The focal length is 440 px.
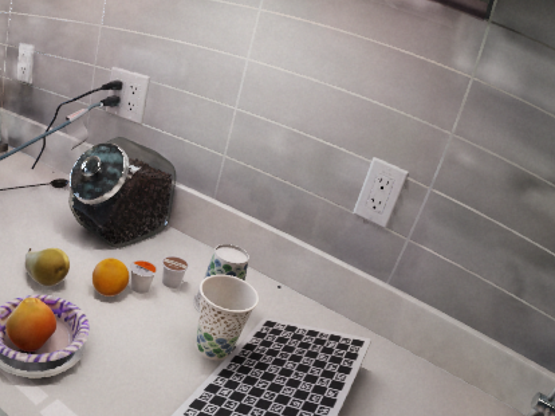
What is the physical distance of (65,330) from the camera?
594mm

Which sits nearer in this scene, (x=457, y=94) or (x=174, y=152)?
(x=457, y=94)

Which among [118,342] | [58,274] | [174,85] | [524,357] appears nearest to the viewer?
[118,342]

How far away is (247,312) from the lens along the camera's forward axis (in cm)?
61.5

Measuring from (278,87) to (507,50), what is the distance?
422 millimetres

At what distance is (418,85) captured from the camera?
0.722 m

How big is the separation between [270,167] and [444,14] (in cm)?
43.9

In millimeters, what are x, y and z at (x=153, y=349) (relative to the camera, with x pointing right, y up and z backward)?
(-185, -214, -628)

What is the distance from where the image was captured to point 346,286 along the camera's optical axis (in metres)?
0.851

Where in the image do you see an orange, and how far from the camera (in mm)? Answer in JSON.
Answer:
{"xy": [113, 274], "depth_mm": 690}

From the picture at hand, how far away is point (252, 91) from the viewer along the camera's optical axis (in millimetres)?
848

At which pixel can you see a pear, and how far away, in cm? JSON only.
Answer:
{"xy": [47, 273], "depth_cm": 64.6}

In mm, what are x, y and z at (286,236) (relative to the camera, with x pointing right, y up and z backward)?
(17, -57, -884)

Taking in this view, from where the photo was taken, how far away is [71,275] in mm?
724

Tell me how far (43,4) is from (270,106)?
0.718m

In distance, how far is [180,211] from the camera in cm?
97.1

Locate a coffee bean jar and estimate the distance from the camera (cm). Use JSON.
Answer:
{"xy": [145, 214], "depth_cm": 87.4}

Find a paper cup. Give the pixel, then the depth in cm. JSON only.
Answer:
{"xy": [221, 321], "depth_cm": 60.8}

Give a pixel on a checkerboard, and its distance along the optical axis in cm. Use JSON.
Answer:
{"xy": [271, 396], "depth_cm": 56.9}

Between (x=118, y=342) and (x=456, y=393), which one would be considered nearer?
(x=118, y=342)

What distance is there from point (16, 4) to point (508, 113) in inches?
49.29

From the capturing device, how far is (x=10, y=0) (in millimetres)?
1049
